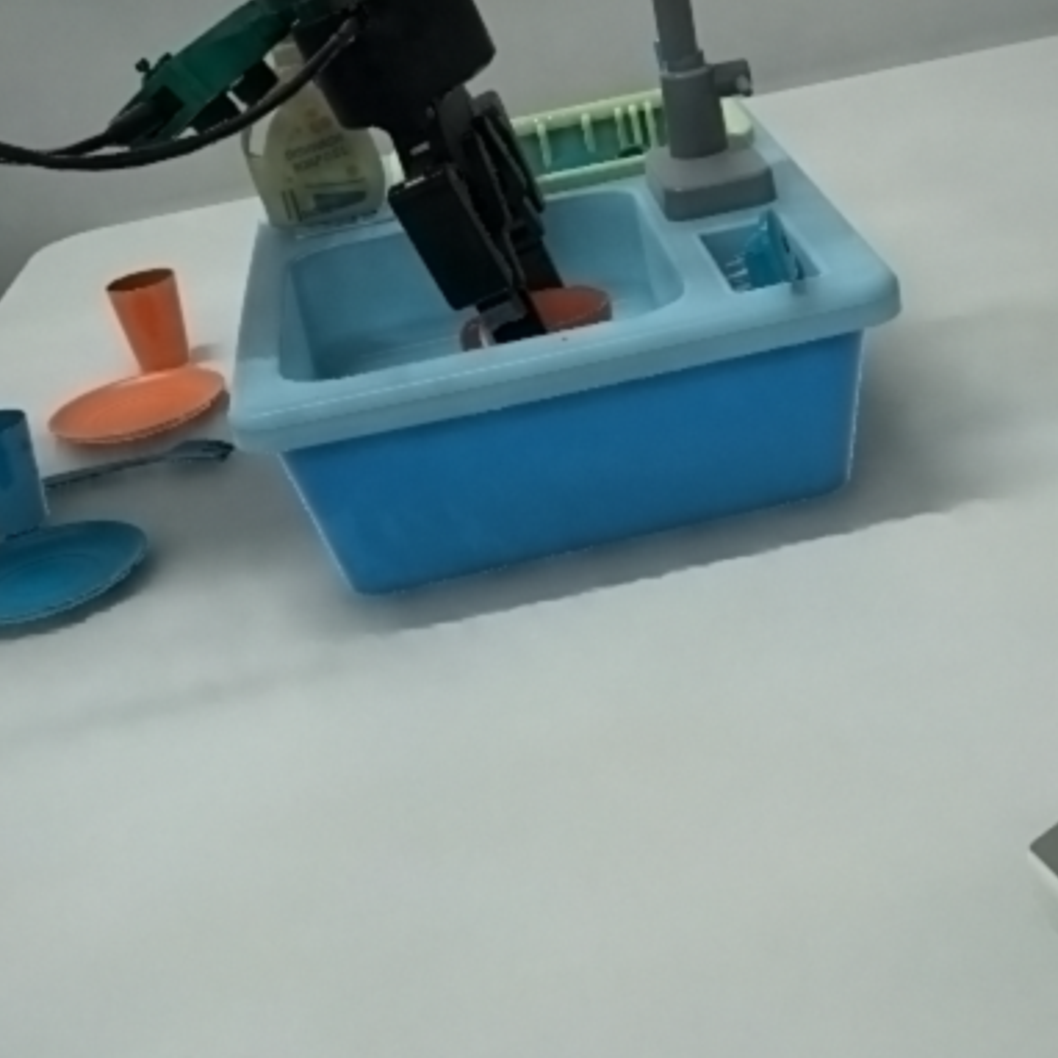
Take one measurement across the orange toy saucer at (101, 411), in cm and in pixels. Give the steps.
Actual size ≈ 9.7 cm
Edge pixels: (47, 429), (224, 385)
Size in pixels = √((224 − 47)² + (429 − 385)²) = 182 px
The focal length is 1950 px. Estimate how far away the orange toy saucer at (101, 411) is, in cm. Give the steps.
Distance from the camera = focal length × actual size / size in pixels = 1950 × 9.7 / 182 = 103.9 cm
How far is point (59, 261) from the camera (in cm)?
143.5
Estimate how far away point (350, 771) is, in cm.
69.1
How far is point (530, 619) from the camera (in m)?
0.773
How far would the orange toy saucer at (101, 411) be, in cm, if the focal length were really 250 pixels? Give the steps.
Distance from the camera = focal length × actual size / size in pixels = 250 × 9.7 / 182 = 13.3 cm
